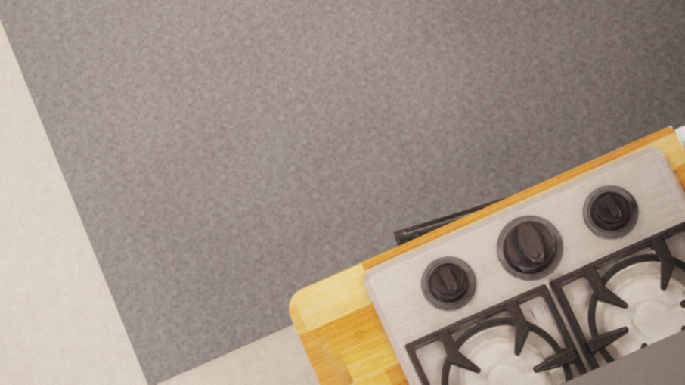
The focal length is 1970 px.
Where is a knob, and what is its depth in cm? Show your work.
Location: (524, 248)
Edge pixels: (502, 247), (557, 247)
Size in the image = 557 - 502 = 55 px
Real size ~ 4.8 cm
Depth = focal length * real size / size in the image = 1970 * 4.8 / 55 = 171.9 cm
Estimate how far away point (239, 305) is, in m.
2.320
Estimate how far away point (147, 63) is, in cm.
241.6
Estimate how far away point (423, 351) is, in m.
1.738
